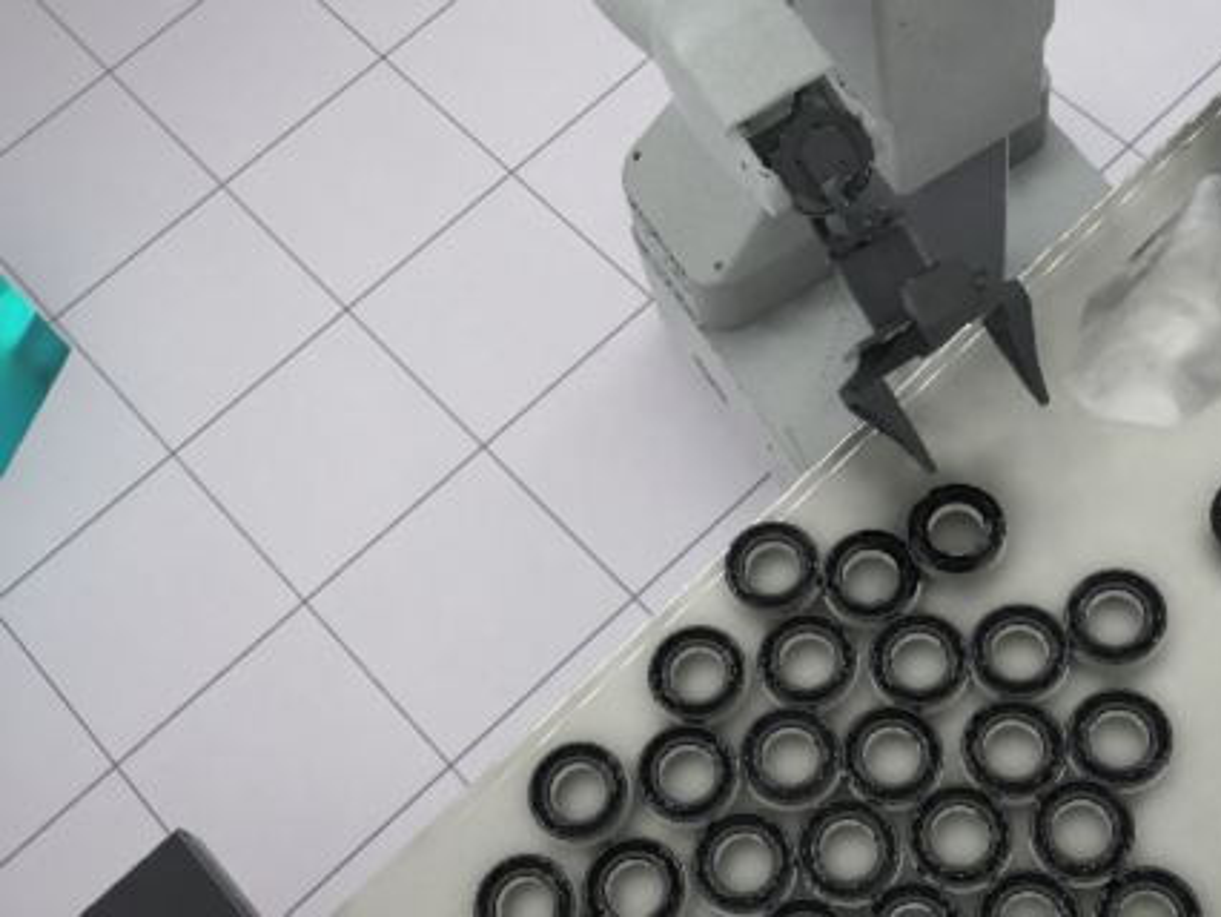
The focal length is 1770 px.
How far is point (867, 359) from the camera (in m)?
1.238
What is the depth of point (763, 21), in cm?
122.7
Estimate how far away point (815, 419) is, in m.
1.997
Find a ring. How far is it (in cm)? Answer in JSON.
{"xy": [1047, 886], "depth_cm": 120.1}
